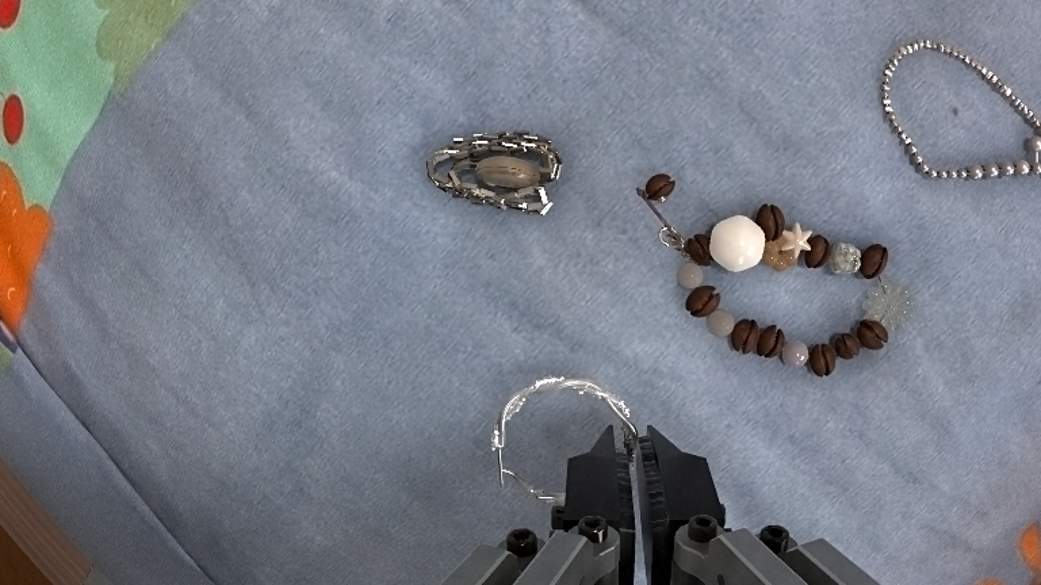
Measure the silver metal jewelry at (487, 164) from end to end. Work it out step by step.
True size ≈ 4.1 cm
Endpoints: (434, 155), (558, 178)
Apparent size = sqrt((558 - 434)^2 + (178 - 155)^2) = 126 px
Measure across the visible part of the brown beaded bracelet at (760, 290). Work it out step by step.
True size ≈ 4.4 cm
Endpoints: (738, 351), (785, 225)
Apparent size = sqrt((785 - 738)^2 + (351 - 225)^2) = 134 px
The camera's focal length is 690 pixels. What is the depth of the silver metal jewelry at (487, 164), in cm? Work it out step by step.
Depth = focal length * true size / apparent size = 690 * 4.1 / 126 = 22.5 cm
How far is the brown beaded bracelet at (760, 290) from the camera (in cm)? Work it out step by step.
Depth = focal length * true size / apparent size = 690 * 4.4 / 134 = 22.7 cm
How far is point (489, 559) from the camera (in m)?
0.102
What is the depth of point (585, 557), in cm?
10.9
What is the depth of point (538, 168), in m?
0.217
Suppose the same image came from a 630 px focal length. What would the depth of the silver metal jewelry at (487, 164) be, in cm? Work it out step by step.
Depth = focal length * true size / apparent size = 630 * 4.1 / 126 = 20.5 cm
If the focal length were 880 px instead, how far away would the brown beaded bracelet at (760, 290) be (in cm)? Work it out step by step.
Depth = focal length * true size / apparent size = 880 * 4.4 / 134 = 28.9 cm
